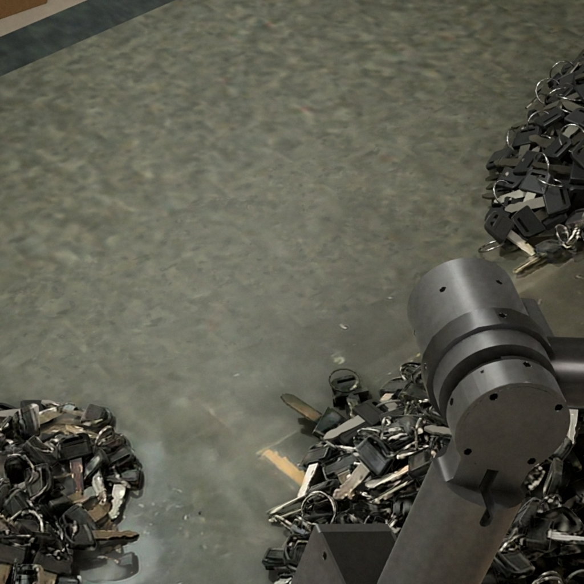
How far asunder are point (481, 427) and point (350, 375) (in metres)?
0.453

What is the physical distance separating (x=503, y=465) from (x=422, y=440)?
0.340m

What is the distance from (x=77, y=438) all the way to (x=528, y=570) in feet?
1.141

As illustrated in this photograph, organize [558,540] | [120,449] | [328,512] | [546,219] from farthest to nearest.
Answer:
[546,219]
[120,449]
[328,512]
[558,540]

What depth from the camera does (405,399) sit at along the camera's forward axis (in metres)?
1.016

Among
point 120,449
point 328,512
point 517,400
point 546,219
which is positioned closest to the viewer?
point 517,400

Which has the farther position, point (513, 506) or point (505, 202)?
point (505, 202)

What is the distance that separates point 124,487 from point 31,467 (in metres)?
0.066

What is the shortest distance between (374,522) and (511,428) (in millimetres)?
330

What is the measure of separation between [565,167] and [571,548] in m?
0.415

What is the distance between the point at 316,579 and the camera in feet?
2.388

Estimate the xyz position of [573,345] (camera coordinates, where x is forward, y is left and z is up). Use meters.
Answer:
(0.644, -0.127, -0.024)

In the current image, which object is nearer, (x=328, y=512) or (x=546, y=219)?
(x=328, y=512)

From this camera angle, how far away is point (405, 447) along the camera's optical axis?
3.049ft

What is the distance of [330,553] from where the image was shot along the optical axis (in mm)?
718

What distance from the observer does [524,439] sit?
616 millimetres

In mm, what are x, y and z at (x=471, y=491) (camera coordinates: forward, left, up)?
(623, -78, -87)

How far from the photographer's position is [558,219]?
117.4cm

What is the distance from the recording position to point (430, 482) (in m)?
0.632

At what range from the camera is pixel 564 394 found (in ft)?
2.102

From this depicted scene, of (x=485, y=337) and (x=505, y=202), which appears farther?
(x=505, y=202)

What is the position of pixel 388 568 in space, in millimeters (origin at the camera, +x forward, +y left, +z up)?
(662, -45, -128)

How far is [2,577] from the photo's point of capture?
0.928 metres
